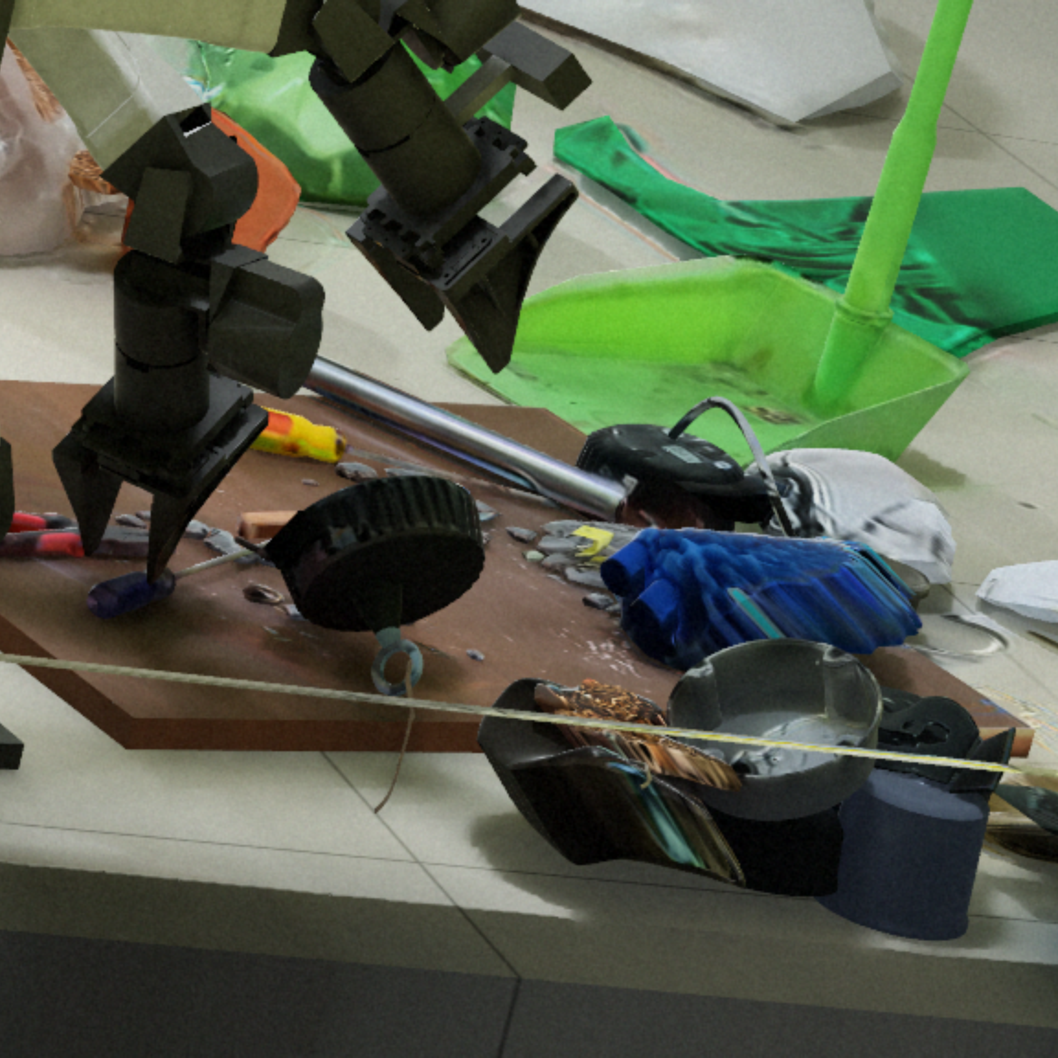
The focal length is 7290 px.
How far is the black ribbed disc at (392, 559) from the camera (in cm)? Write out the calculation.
Real size ≈ 12.3 cm
Endpoints: (328, 627), (462, 486)
Size in the image = √((462 - 328)² + (627 - 486)²) = 195 px
Depth = focal length · real size / size in the image = 7290 · 12.3 / 195 = 459.8 cm
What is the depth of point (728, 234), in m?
5.69
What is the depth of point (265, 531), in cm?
462.8
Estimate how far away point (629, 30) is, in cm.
628.1
